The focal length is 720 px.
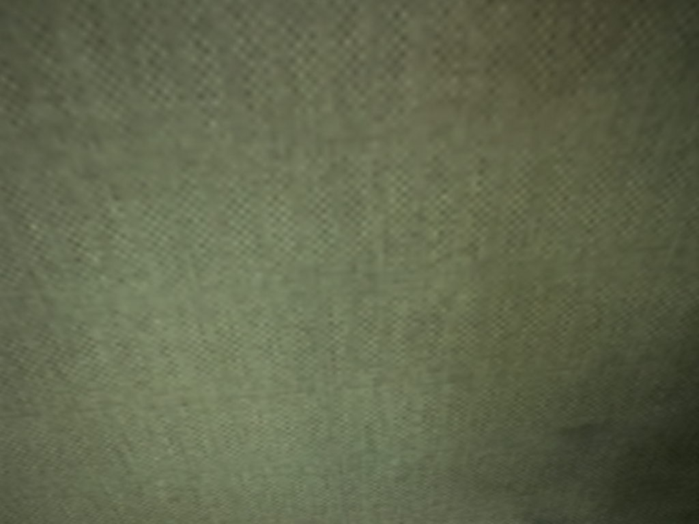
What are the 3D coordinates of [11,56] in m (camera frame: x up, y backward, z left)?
(0.044, -0.155, 0.073)

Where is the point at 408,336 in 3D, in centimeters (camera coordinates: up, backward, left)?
(-2.4, -23.5, -1.9)

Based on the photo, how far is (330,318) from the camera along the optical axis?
22.5cm

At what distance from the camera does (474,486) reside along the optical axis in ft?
1.024

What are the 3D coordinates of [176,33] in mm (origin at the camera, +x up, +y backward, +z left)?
(49, -154, 37)

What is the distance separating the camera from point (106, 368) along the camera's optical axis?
0.233 meters

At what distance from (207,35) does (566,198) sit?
105 mm

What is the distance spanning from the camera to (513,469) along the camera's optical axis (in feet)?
0.999

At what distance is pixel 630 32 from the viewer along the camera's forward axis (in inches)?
6.45

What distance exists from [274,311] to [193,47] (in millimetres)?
89

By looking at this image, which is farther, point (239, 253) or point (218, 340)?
point (218, 340)

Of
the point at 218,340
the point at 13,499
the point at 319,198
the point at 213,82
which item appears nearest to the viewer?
the point at 213,82

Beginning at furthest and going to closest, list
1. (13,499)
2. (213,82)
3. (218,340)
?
(13,499) > (218,340) > (213,82)

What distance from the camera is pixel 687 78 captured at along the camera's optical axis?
174 mm

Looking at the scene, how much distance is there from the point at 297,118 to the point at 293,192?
0.023 meters

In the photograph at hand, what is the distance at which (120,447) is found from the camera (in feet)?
0.874

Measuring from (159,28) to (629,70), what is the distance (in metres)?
0.109

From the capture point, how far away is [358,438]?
27.6 centimetres

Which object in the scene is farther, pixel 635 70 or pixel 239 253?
pixel 239 253

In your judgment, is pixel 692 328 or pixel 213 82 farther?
pixel 692 328

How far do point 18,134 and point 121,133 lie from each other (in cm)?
2.4

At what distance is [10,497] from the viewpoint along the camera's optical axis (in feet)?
0.933

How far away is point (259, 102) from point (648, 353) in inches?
6.59
